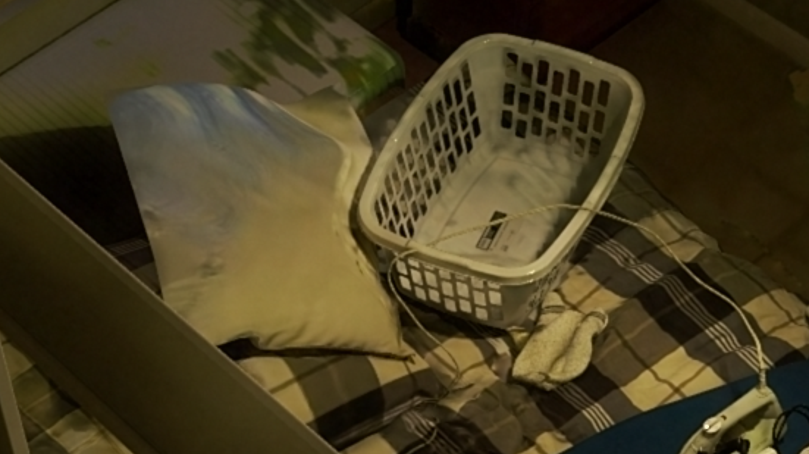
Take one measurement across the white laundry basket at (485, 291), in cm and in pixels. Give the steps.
Physical size ≈ 58.1 cm
Edge pixels: (420, 302), (565, 48)
Size in pixels = √((565 - 420)² + (302 - 48)²) = 292 px
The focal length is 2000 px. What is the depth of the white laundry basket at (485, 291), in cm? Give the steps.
Distance from the camera = focal length × physical size / size in pixels = 2000 × 58.1 / 292 = 397.9 cm
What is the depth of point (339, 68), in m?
4.353
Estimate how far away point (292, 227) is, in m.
3.710
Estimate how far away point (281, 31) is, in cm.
442.8
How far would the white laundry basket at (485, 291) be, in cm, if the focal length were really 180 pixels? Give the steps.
Distance from the camera = focal length × physical size / size in pixels = 180 × 58.1 / 292 = 35.8 cm
